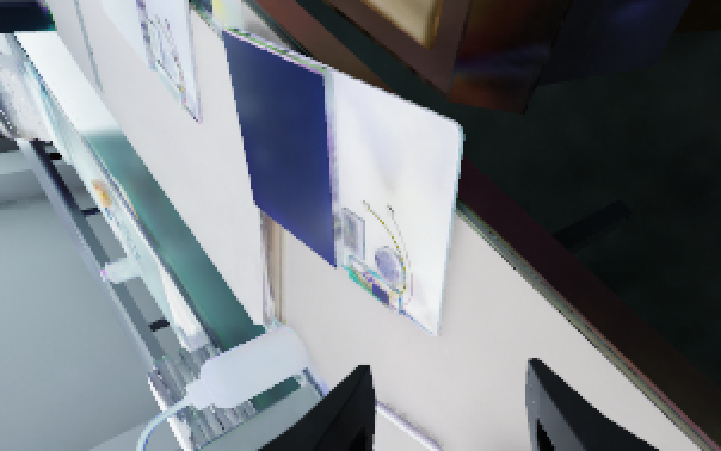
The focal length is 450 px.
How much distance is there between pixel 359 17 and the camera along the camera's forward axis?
0.433 meters

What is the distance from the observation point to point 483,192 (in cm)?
26.0

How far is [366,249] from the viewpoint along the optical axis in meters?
0.343

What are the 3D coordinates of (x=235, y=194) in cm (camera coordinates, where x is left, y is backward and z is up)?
(12.0, -53.5, 2.5)

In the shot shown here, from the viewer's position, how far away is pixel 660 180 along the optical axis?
81.0cm

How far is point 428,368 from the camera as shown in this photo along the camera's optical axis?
0.331 m

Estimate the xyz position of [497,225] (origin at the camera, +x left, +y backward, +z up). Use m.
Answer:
(-0.080, -0.240, -0.002)

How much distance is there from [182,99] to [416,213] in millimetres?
366

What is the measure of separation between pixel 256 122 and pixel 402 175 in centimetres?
16.5

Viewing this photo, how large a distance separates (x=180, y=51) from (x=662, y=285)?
36.60 inches

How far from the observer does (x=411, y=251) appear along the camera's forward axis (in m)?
0.297

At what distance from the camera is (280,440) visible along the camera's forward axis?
0.244ft

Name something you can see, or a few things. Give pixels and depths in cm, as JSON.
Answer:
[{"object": "white squeeze bottle", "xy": [273, 354], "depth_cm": 53.1}]

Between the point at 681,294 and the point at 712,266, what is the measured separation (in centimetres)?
9.3

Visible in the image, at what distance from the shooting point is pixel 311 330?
512 mm
